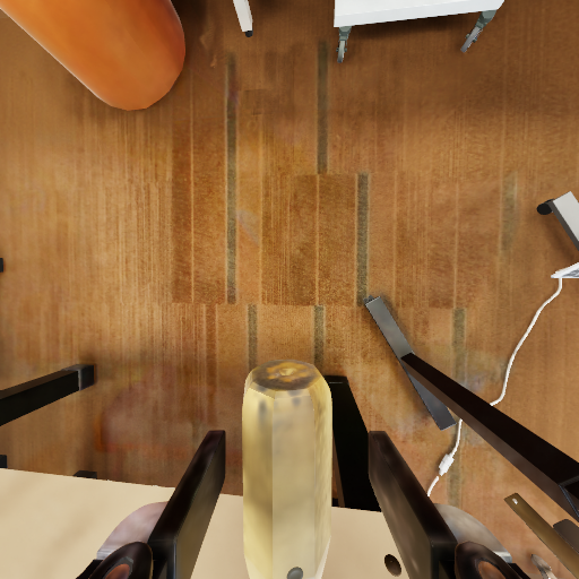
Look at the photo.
closest between the clamp at [563, 539] and the foosball rod at [271, 435] = the foosball rod
the spot at pixel [413, 100] camera range = 821 mm
the spot at pixel [83, 269] observed depth = 1002 mm
